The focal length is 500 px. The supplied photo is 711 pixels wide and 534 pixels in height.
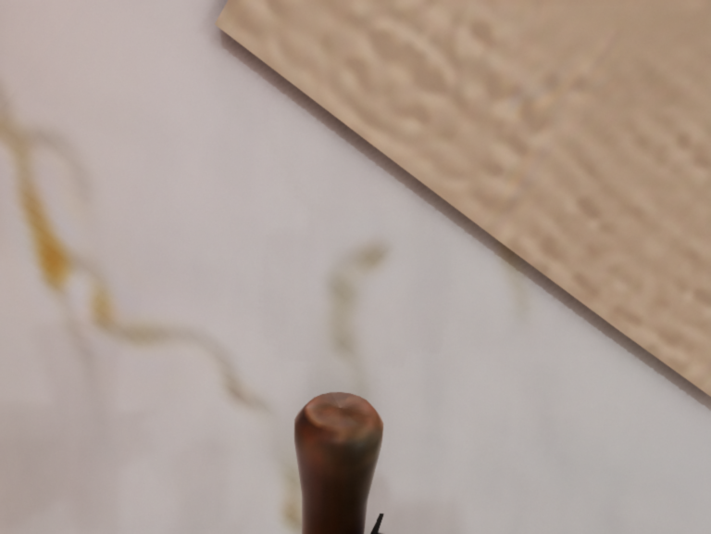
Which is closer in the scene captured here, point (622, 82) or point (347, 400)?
point (347, 400)

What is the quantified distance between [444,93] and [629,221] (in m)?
0.05

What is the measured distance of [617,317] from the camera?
127mm

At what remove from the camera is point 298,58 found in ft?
0.37

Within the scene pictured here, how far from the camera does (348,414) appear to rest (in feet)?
0.26

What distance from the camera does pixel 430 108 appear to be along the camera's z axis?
115 millimetres

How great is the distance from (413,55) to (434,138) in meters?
0.02

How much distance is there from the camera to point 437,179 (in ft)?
0.39

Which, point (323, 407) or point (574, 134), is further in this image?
point (574, 134)

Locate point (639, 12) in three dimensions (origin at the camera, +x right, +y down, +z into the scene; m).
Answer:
(0.062, -0.055, 0.109)

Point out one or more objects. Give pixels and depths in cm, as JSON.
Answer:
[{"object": "reddish-brown rod", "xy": [353, 432], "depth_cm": 7.5}]

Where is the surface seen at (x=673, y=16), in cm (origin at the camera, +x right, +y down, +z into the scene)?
(6.9, -5.5, 10.9)

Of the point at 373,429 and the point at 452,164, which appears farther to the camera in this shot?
the point at 452,164

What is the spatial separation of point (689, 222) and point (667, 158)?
0.02 metres

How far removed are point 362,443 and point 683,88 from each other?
10.6 cm

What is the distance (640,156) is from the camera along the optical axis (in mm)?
117

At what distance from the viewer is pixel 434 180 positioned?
0.12 metres

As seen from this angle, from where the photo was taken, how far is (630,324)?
0.13 meters
